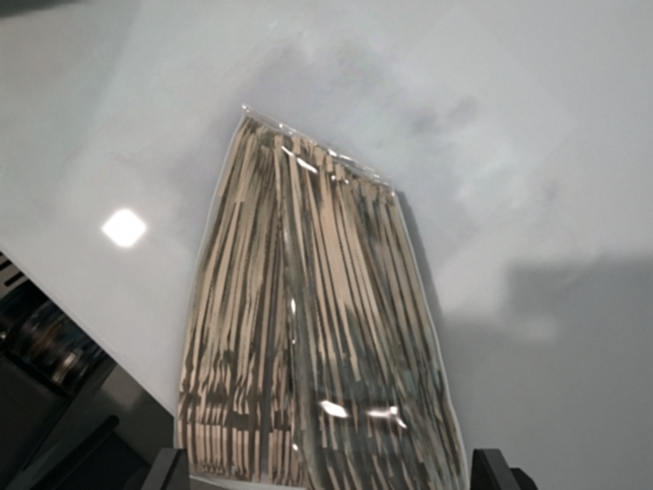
Tell me how to nudge the arm so it's aiming right at the surface at (470, 11).

right by 0.081 metres, up by 0.162 metres

Give me the side offset to the surface at (652, 430), measured from the fingertips.

right by 0.193 metres

Is the surface at (548, 300) further left than the gripper is?

no

